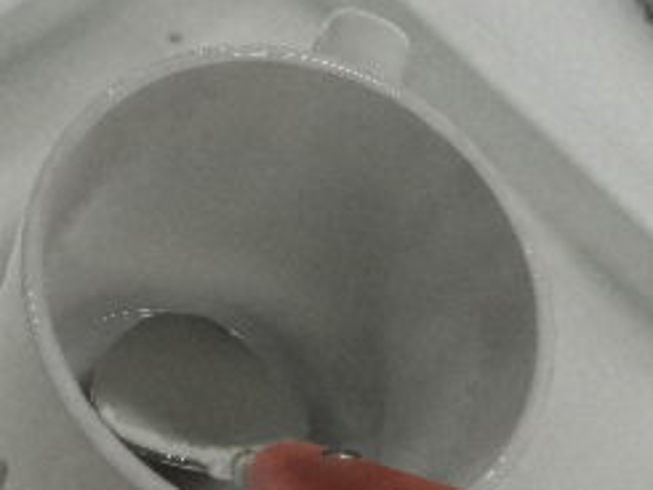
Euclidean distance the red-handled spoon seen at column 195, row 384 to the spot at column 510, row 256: 83 millimeters.
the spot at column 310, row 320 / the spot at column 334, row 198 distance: 40 millimeters.
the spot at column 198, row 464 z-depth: 225 millimeters.
